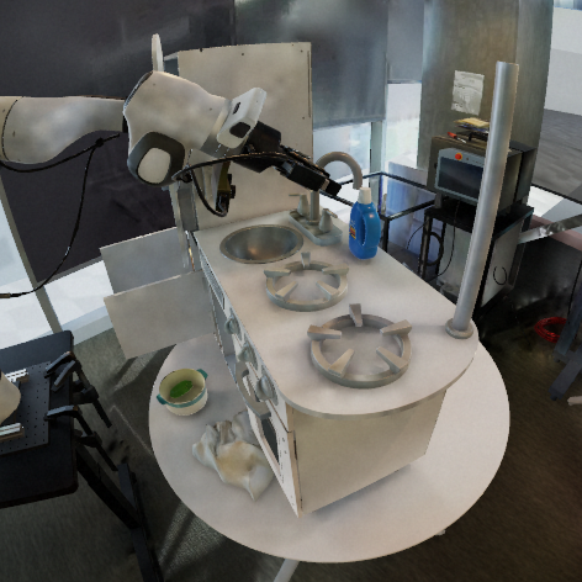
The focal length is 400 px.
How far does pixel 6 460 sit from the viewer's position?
0.727m

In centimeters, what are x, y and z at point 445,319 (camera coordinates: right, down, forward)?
(22.5, 4.3, 54.4)

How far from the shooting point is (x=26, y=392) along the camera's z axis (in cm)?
89.4

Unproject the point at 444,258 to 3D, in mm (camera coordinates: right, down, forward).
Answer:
(943, -201, 2300)

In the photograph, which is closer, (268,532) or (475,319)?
(268,532)

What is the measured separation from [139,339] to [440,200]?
5.843ft

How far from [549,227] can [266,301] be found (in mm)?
2080

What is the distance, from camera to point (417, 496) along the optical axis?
0.749 metres

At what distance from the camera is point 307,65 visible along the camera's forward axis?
73.7 centimetres

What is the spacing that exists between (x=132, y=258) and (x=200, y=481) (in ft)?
2.054

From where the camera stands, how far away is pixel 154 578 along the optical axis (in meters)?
1.104

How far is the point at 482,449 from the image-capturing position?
32.40 inches

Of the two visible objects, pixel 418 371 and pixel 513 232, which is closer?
pixel 418 371

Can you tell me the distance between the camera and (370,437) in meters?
0.609

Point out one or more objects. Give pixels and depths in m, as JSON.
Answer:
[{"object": "blue bottle", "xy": [363, 216], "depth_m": 0.644}, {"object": "white toy kitchen", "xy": [363, 393], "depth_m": 0.444}, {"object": "toy pot", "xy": [199, 400], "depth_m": 0.967}, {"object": "sink basin", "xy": [263, 245], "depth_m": 0.840}]

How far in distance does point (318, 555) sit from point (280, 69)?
97.8cm

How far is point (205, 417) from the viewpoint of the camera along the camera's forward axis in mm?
973

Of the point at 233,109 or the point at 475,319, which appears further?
the point at 475,319
